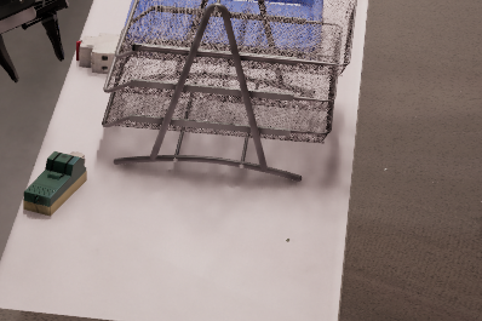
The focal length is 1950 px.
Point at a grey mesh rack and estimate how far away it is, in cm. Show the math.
Location: (236, 55)
Opposite edges: (109, 70), (336, 91)
Size in pixels = sqrt((336 - 109)**2 + (91 - 70)**2) = 228 px
Physical size ~ 33.9 cm
Distance = focal length * physical size / size in pixels = 1950 * 33.9 / 228 = 289.9 cm
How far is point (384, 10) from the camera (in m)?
3.15
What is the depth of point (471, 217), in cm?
257.7
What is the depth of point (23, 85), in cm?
476.0
